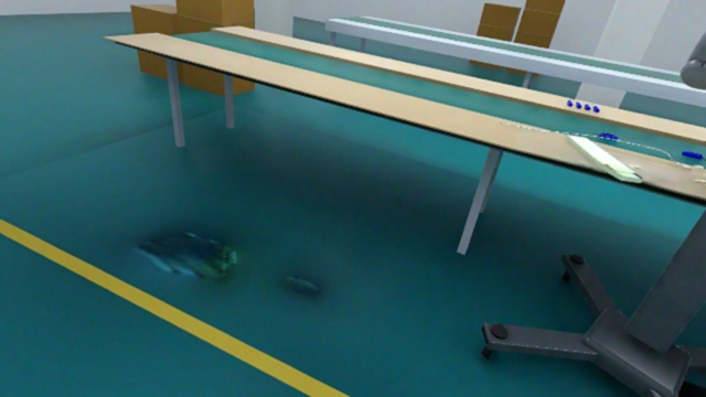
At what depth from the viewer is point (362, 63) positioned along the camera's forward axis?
224.8cm

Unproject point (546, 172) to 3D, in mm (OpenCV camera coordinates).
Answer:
(1458, -195, 2929)

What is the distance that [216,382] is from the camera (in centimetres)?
119.9

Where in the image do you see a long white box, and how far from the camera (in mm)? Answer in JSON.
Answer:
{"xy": [610, 162], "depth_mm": 1277}

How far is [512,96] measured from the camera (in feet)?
6.479

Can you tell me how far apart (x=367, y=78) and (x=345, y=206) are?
0.694 meters

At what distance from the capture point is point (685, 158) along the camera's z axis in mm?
1516

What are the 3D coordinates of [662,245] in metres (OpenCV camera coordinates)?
(1.761, 0.267, 2.213)

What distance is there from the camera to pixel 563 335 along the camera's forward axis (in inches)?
53.49

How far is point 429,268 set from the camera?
5.878 feet

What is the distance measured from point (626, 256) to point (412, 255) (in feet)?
3.908

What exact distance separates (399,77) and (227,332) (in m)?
1.533

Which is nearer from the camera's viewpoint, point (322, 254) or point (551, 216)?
point (322, 254)

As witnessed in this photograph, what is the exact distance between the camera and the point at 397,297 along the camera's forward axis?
1608 millimetres

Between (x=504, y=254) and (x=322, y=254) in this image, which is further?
(x=504, y=254)

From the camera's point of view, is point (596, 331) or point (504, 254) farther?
point (504, 254)

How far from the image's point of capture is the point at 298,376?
4.089ft

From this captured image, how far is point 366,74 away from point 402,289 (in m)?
1.158
